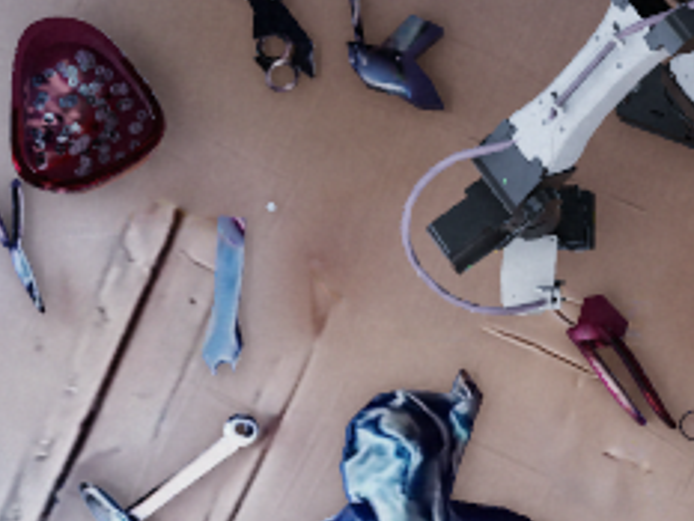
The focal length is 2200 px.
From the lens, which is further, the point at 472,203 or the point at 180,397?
the point at 180,397

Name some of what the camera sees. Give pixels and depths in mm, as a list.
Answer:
- blue spanner [221, 320]: 2315 mm
- red handled pliers [588, 334]: 2275 mm
- red parts tray [108, 111]: 2379 mm

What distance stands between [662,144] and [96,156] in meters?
0.602

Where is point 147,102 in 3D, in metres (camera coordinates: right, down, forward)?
(-0.214, -0.169, 2.362)

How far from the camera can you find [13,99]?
2365 millimetres

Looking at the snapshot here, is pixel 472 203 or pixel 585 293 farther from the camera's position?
pixel 585 293

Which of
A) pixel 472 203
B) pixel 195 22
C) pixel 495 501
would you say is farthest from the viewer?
pixel 195 22

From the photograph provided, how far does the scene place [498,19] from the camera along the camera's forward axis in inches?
94.50

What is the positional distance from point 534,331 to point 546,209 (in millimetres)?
267

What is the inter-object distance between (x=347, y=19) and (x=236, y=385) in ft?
1.397

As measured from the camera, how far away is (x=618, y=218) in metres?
2.322

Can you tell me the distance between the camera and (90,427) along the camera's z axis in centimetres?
229.5

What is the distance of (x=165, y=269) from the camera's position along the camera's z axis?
2342 millimetres

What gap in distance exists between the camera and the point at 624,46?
1.923 m

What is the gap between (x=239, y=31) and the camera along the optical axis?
7.937 feet

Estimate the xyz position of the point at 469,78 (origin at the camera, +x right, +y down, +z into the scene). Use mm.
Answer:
(131, -194, 2382)

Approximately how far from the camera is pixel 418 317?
7.564ft

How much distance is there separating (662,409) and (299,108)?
507 millimetres
